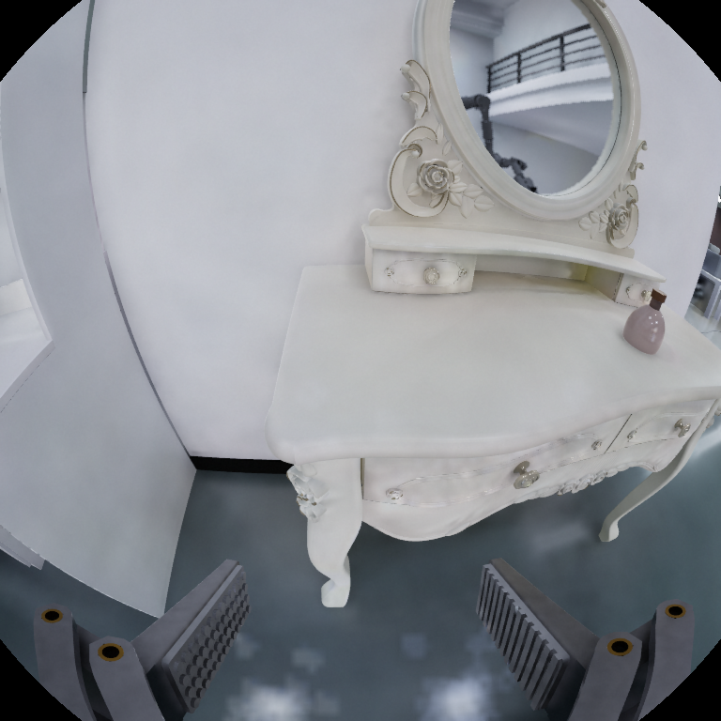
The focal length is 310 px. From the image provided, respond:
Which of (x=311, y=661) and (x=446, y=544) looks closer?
(x=311, y=661)

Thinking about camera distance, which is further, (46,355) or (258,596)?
(258,596)

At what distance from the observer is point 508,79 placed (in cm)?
38.4

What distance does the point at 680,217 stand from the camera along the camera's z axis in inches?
21.26

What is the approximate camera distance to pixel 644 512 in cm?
79.5

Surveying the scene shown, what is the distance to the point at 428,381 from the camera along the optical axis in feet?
1.055

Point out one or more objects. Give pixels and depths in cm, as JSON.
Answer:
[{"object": "small pink bottle", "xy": [650, 335], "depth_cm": 35.6}, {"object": "cream furniture", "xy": [523, 165], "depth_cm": 49.3}]

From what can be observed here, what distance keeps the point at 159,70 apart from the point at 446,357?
2.544 feet

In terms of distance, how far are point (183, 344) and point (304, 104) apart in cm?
63.4

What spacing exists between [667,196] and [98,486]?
168.7 centimetres

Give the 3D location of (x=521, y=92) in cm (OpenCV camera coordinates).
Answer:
(31.7, -52.7, 39.8)

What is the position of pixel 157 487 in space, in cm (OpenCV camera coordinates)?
(-61.0, 38.2, 75.1)

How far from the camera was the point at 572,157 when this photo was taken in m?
0.472

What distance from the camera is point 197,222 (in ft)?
1.837

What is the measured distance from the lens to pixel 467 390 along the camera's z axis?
0.310 metres

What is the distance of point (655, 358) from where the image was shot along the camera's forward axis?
364 mm

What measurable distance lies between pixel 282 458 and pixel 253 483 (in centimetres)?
89.4

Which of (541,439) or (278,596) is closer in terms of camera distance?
(541,439)
